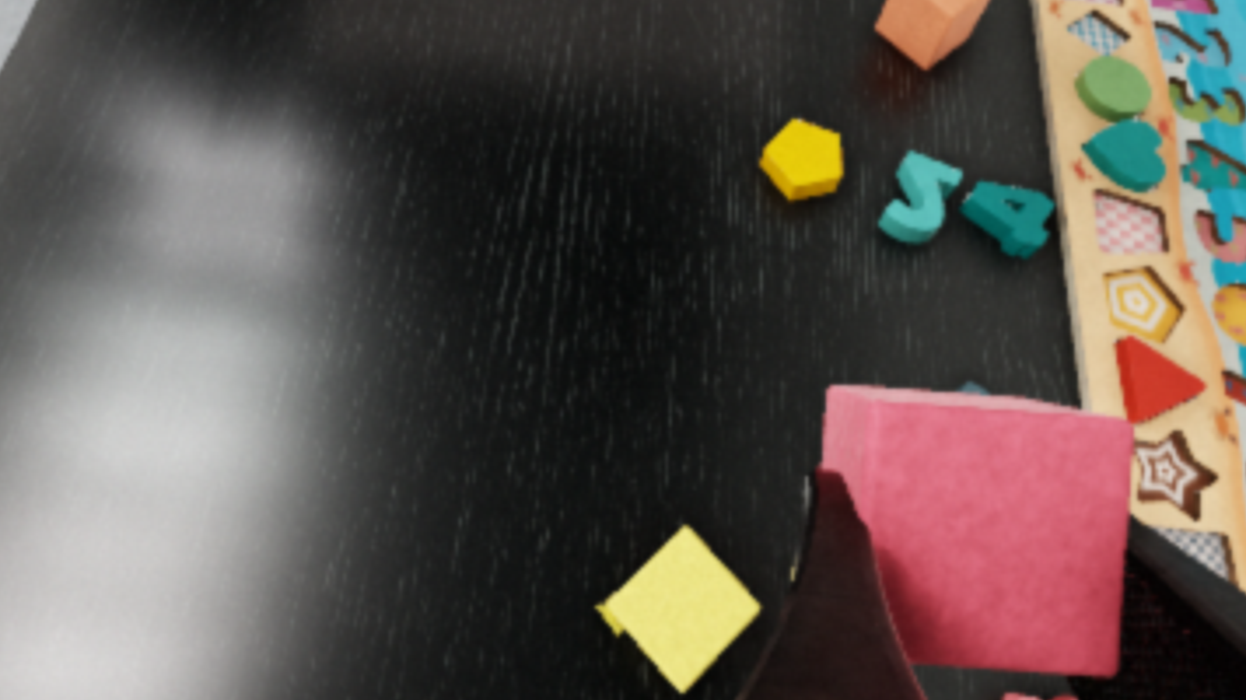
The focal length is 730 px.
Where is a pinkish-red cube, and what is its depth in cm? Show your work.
Pixel: (1027, 540)
Edges: (963, 667), (982, 396)
Apparent size = √((982 − 963)² + (667 − 396)²) = 272 px
True size ≈ 3.7 cm
Depth = focal length × true size / apparent size = 730 × 3.7 / 272 = 9.9 cm
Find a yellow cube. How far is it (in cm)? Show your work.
Pixel: (677, 617)
Edges: (641, 567), (720, 653)
Apparent size = √((720 − 641)² + (653 − 567)²) = 117 px
True size ≈ 3.5 cm
Depth = focal length × true size / apparent size = 730 × 3.5 / 117 = 21.8 cm
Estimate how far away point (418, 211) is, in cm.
30.2
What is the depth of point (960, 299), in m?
0.312
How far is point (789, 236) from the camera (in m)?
0.315
